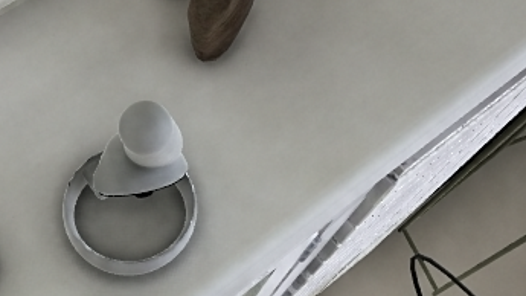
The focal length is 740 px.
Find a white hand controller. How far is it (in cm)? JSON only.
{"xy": [156, 154], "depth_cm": 43.9}
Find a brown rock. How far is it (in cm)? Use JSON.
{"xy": [223, 0], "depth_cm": 52.7}
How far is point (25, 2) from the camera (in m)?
0.595
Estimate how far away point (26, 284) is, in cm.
51.1
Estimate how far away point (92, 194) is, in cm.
53.9
